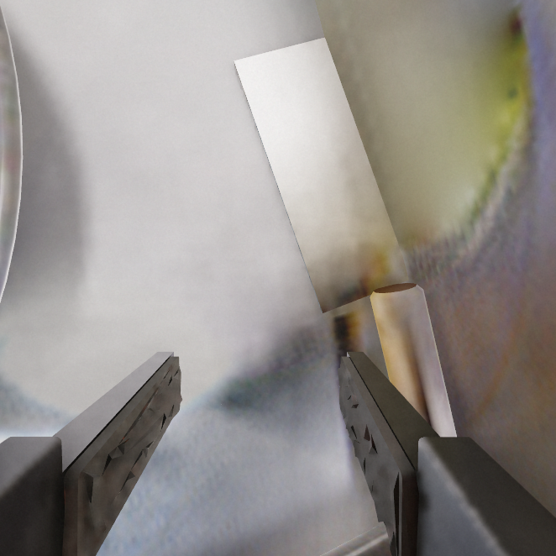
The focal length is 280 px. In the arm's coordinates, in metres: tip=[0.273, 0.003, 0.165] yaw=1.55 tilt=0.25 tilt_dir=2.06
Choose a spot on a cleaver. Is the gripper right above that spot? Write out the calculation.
Cleaver: at (309, 175)
Where the gripper would land: (238, 326)
Error right in the image ≈ 0.037 m
Error up in the image ≈ 0.084 m
Image right, in the arm's axes = (cos(yaw), sin(yaw)) = (cos(1.55), sin(1.55)) = (0.021, 1.000)
Image up, in the arm's axes = (-sin(yaw), cos(yaw)) = (-1.000, 0.021)
Move = error right × image right + error up × image up = 0.037 × (0.021, 1.000) + 0.084 × (-1.000, 0.021) = (-0.083, 0.039) m
Goal = tip + move = (0.273, 0.003) + (-0.083, 0.039) = (0.190, 0.042) m
Length of the move = √((-0.083)² + 0.039²) = 0.092 m
Lined up (within 0.02 m)? 0.092 ≥ 0.02, so no
